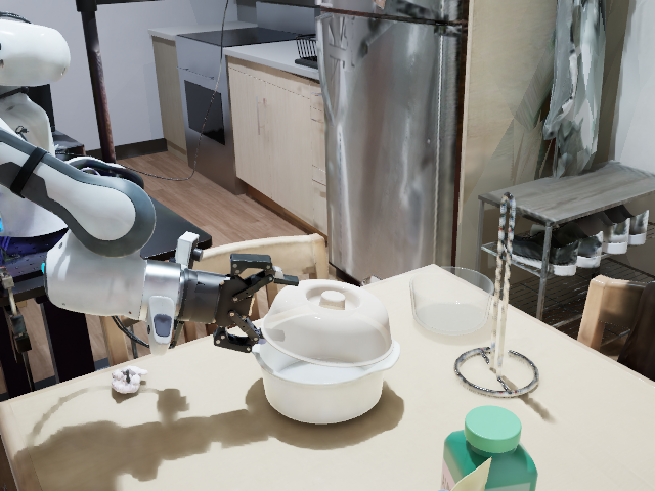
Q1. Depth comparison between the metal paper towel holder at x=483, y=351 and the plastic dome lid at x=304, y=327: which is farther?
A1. the metal paper towel holder

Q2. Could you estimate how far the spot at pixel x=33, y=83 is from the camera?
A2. 4.1 feet

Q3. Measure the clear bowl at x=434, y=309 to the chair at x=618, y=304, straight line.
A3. 1.0 feet

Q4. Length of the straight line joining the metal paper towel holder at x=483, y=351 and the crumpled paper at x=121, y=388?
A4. 2.0 feet

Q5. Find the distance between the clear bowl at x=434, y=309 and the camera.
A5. 4.0 feet

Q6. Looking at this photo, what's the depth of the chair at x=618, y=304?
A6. 4.0 feet

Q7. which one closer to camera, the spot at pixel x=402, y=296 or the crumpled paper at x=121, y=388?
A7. the crumpled paper at x=121, y=388

